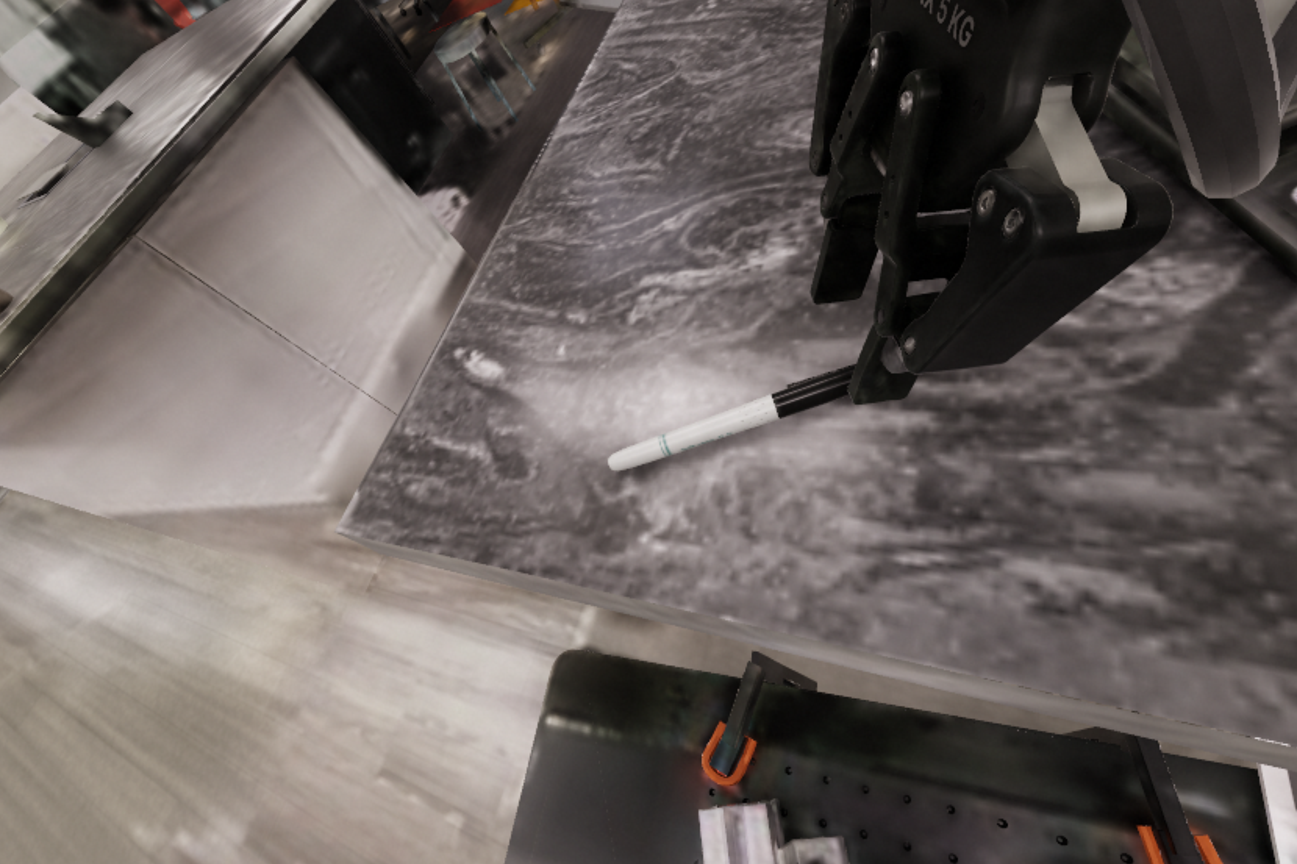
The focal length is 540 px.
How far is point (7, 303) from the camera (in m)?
1.024
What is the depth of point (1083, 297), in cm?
12.1
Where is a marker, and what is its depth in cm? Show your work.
Pixel: (749, 414)
Endpoints: (607, 462), (774, 406)
Size in pixels = √((774 − 607)² + (462 − 406)²) = 176 px
Real size ≈ 8.6 cm
Distance from the camera = focal length × real size / size in pixels = 540 × 8.6 / 176 = 26.4 cm
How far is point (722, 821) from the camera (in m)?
0.342
